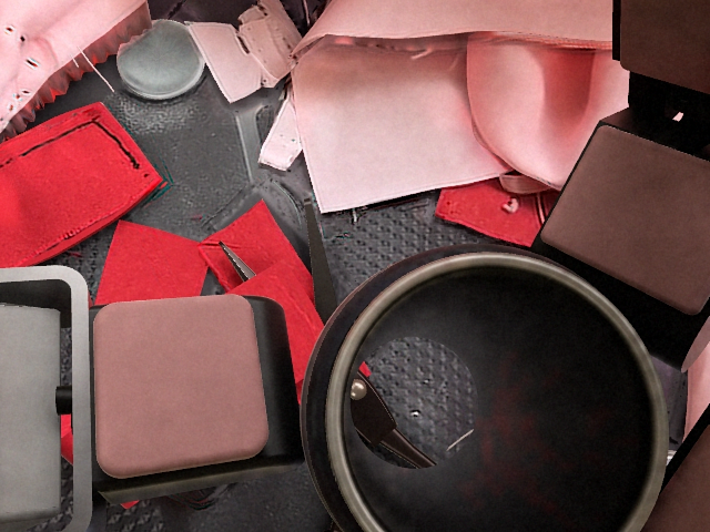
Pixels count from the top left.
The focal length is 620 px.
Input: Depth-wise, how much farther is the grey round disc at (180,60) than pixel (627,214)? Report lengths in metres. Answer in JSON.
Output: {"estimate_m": 0.165}
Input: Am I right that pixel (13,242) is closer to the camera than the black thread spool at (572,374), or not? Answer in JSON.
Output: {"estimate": false}
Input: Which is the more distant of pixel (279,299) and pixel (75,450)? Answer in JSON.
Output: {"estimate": "pixel (279,299)"}
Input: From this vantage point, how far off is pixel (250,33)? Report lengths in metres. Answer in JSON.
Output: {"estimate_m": 0.250}
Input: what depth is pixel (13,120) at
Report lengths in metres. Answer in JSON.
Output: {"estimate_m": 0.231}
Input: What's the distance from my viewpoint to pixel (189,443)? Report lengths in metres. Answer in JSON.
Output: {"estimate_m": 0.075}
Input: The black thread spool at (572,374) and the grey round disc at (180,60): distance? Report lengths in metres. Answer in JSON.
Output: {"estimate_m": 0.217}
